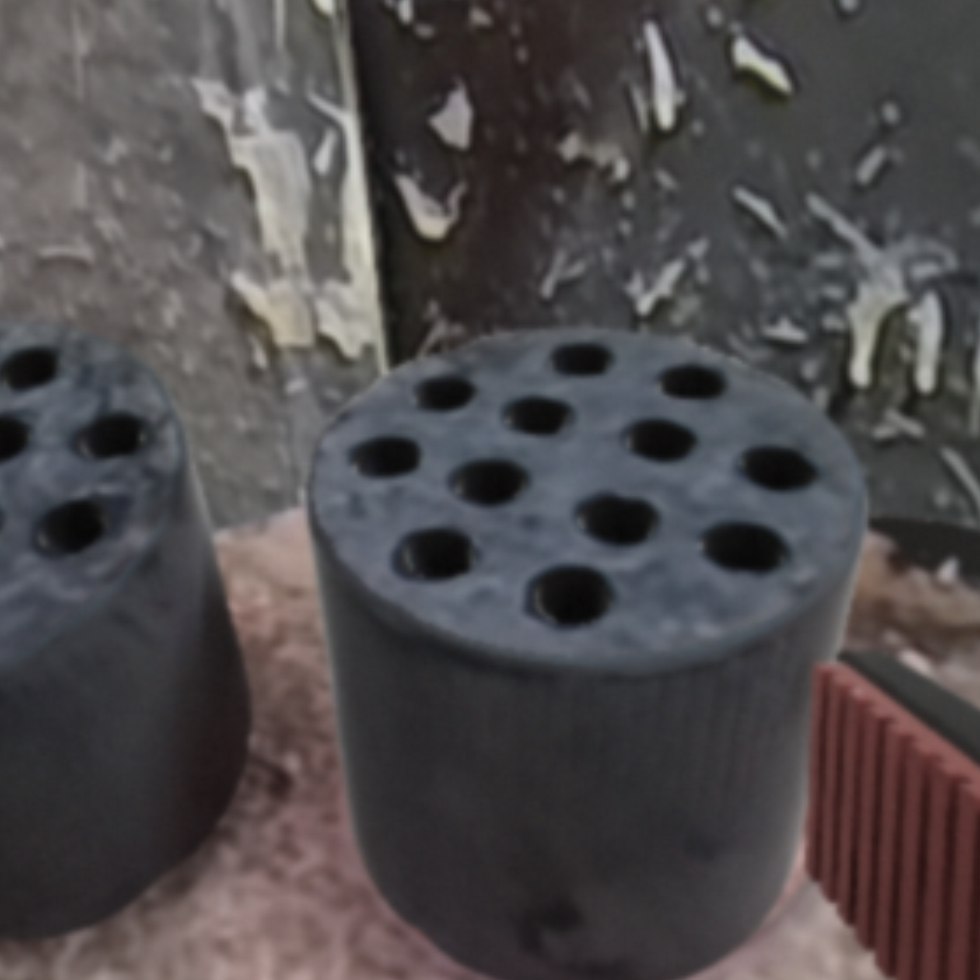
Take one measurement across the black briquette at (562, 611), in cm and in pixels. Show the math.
Physical size ≈ 13.1 cm
Opposite edges: (483, 976), (624, 332)
Size in pixels = √((624 − 483)² + (976 − 332)²) = 659 px
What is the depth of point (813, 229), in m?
0.361
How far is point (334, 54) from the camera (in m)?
0.385
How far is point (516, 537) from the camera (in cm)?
19.5
